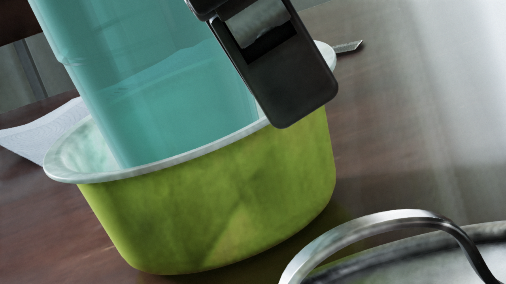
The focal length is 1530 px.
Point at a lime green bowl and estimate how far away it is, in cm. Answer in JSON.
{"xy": [184, 218], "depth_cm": 61.1}
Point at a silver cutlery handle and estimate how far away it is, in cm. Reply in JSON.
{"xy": [337, 48], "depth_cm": 90.2}
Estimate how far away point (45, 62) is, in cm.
228.5
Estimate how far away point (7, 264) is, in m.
0.741
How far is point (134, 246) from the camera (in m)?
0.632
